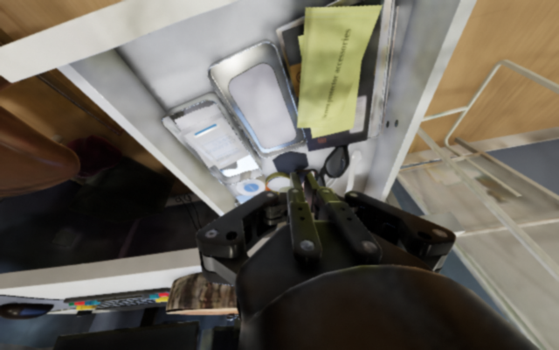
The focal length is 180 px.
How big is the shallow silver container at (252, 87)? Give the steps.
True size ≈ 15.5 cm
Edge pixels: (238, 50), (273, 156)
Size in the image = sqrt((273 - 238)^2 + (156 - 50)^2) = 112 px
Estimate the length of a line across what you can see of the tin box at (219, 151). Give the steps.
True size ≈ 15.8 cm
Edge pixels: (184, 101), (240, 181)
Size in the image = sqrt((240 - 184)^2 + (181 - 101)^2) = 98 px
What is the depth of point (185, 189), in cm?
139.3
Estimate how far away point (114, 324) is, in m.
0.99
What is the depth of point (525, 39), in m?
0.73
